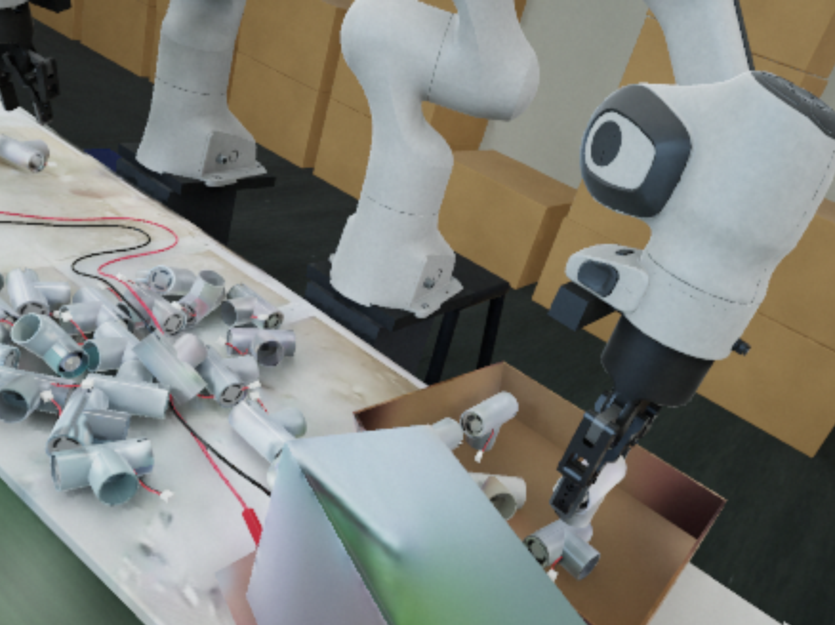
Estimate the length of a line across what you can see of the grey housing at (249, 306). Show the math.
Real span ≈ 6.7 cm
Opposite edges: (221, 304), (276, 308)
Span in the image = √((276 − 221)² + (308 − 304)²) = 55 px
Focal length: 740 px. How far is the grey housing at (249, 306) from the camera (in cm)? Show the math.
Depth = focal length × real span ÷ span in the image = 740 × 6.7 ÷ 55 = 90.1 cm
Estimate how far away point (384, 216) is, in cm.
99.2
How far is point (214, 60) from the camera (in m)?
1.165
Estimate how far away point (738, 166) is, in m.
0.459
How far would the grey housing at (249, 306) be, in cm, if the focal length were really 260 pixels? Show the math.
Depth = focal length × real span ÷ span in the image = 260 × 6.7 ÷ 55 = 31.7 cm
